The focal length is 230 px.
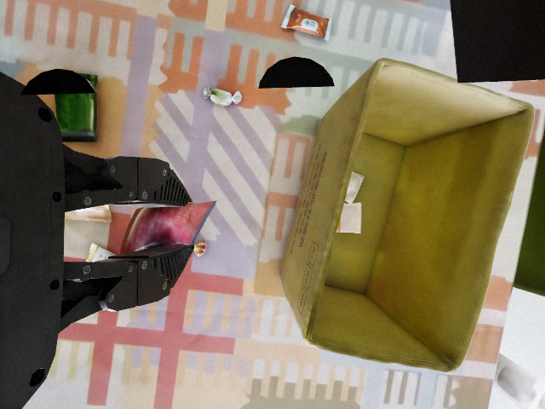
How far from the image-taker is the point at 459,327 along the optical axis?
201 mm

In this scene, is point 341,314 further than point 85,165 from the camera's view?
Yes

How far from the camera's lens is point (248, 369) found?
0.337m

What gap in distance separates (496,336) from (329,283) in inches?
11.44

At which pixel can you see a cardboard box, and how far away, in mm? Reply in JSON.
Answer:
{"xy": [362, 299], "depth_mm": 322}

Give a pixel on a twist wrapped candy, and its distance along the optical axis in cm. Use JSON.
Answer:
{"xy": [227, 97], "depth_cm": 30.7}

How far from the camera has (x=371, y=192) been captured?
0.338m

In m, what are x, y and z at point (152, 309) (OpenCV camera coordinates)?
(-0.166, 0.145, 0.322)

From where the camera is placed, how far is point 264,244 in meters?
0.332

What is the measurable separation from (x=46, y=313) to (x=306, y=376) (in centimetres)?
37.8

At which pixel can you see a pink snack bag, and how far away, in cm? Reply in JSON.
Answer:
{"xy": [160, 230], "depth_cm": 16.6}

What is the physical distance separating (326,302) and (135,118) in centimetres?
33.9

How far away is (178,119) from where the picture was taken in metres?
0.315

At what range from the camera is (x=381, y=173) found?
33.8 centimetres

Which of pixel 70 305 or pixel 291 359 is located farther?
pixel 291 359

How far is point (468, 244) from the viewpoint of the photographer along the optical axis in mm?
212

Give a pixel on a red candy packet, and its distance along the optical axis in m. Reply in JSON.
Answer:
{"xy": [315, 21], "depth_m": 0.310}

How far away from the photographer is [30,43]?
29.6 centimetres

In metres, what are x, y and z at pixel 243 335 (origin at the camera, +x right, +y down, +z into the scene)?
(-0.042, 0.187, 0.335)

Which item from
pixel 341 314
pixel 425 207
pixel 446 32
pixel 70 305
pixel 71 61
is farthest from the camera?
pixel 446 32

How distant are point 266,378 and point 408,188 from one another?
335 mm
